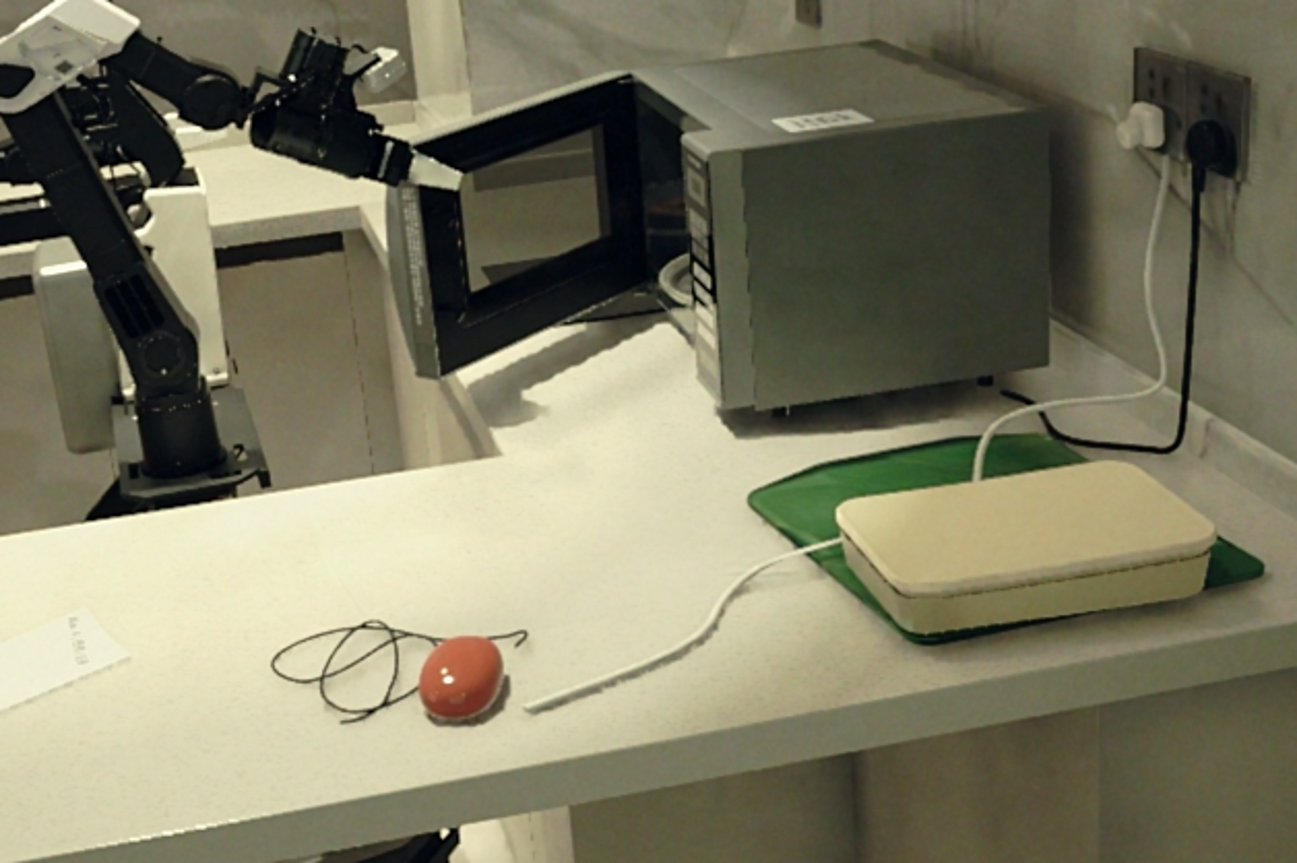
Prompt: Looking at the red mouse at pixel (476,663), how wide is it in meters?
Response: 0.06 metres.

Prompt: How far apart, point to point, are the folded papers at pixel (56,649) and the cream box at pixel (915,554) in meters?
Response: 0.70 metres.

